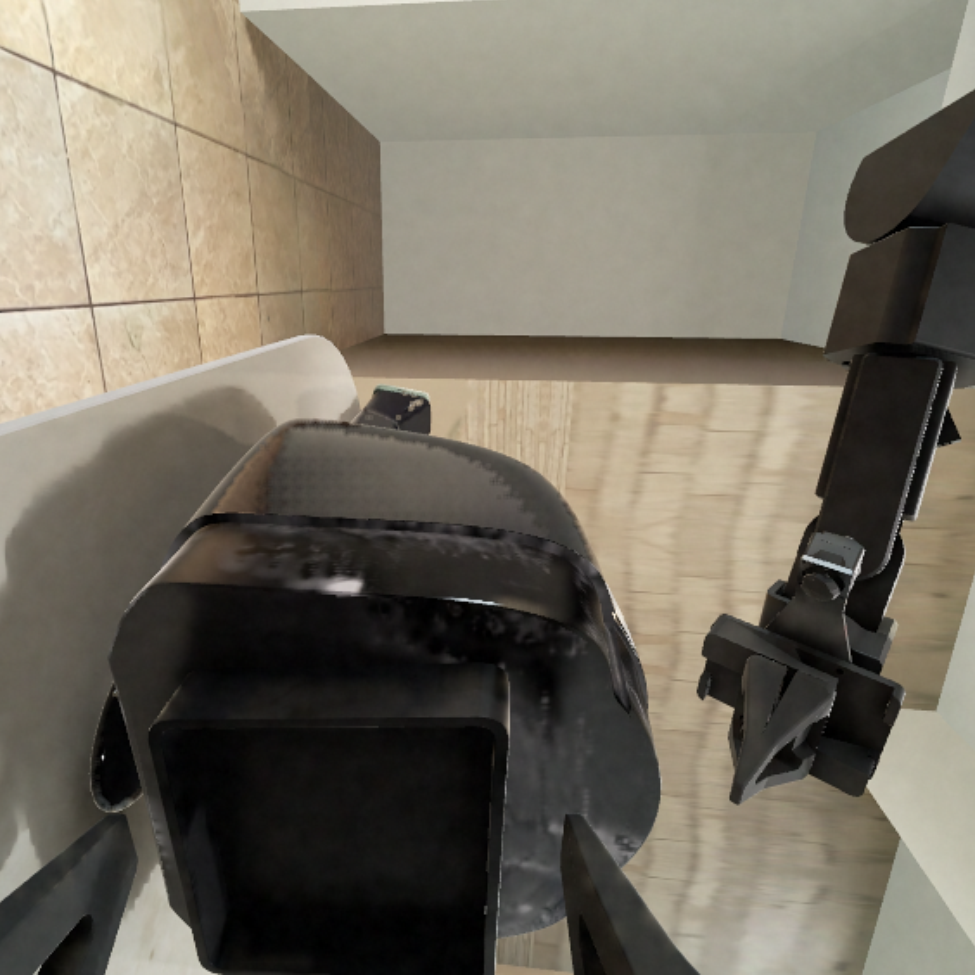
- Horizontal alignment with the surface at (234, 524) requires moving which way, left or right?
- left
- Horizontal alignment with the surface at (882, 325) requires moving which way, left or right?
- right
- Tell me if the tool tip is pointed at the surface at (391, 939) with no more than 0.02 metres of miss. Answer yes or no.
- no
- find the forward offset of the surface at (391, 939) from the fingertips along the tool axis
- 0.6 centimetres
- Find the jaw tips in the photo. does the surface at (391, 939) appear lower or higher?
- lower
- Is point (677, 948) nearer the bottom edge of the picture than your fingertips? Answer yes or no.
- yes
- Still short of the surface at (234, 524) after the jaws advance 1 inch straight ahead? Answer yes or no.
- yes
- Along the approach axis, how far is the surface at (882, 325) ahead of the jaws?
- 32.5 centimetres
